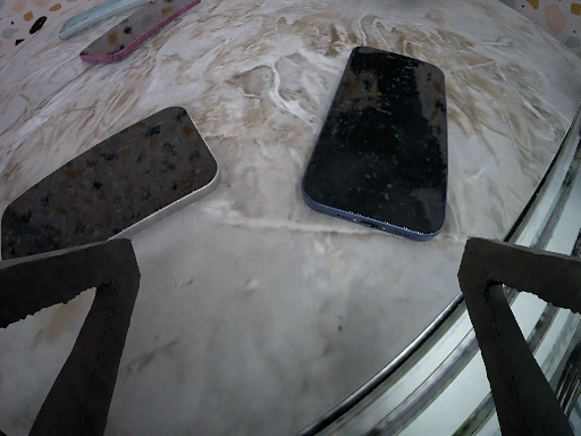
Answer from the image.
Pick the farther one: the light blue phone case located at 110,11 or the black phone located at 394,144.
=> light blue phone case
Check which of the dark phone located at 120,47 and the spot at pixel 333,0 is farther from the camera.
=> spot at pixel 333,0
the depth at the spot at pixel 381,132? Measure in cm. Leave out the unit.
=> 14.9
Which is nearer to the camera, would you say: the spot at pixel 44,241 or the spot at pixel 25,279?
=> spot at pixel 25,279
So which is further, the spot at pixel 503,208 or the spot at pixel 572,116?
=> spot at pixel 572,116
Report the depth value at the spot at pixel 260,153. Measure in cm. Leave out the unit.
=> 15.3
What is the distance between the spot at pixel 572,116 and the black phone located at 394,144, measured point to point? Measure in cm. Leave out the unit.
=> 24.7
